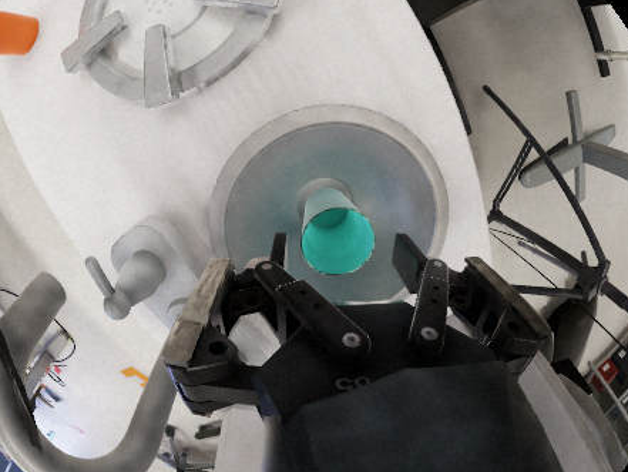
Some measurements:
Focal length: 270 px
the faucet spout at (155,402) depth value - 10.6 cm.
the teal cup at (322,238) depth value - 22.4 cm.
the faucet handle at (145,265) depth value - 14.6 cm.
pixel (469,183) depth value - 17.0 cm.
